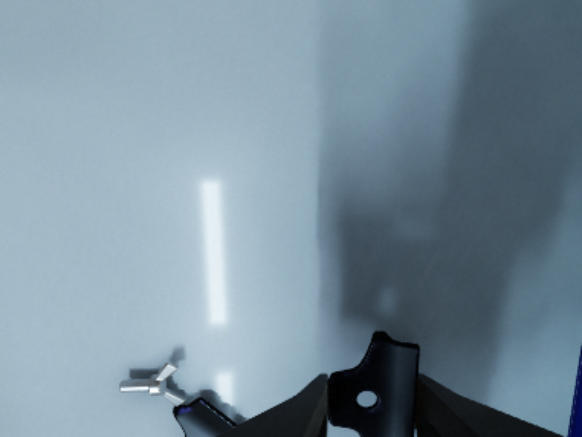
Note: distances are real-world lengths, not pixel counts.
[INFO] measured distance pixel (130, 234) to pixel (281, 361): 77 mm
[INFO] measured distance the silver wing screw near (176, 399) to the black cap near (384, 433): 87 mm
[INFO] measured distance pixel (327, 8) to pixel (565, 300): 141 mm
